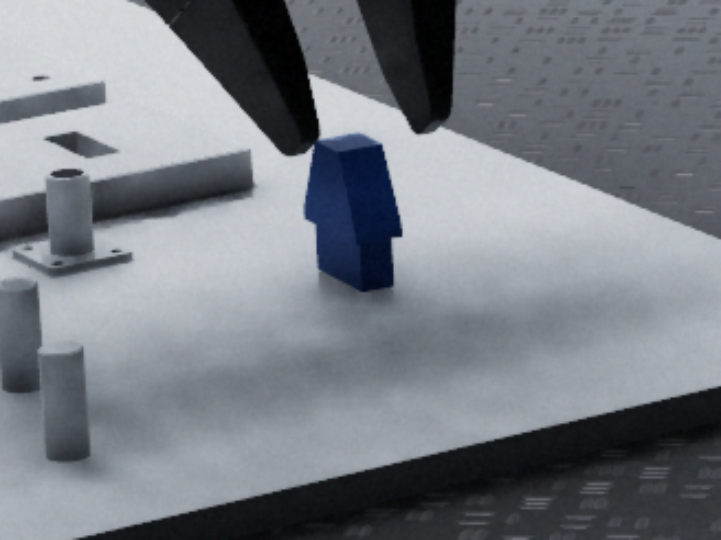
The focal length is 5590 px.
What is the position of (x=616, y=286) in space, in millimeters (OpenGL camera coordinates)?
(46, -3, -1013)

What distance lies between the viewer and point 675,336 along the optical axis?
0.98 m

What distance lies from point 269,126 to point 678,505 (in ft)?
0.44

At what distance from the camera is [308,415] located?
0.95 meters

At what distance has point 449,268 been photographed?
1029 millimetres

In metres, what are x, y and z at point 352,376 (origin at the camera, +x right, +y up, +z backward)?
(-0.001, -0.018, -0.971)

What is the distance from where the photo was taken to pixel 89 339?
3.279ft

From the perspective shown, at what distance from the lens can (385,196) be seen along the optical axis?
101.6cm

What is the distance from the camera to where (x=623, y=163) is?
3.659 ft

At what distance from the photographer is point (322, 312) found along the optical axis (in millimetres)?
1007

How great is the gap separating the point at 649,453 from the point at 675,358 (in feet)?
0.10

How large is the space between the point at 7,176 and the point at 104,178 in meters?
0.02

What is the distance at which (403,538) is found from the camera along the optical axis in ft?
2.99

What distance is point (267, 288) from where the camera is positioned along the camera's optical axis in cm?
102.3

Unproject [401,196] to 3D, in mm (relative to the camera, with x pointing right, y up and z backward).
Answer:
(8, 14, -1077)

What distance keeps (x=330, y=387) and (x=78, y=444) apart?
0.174 feet
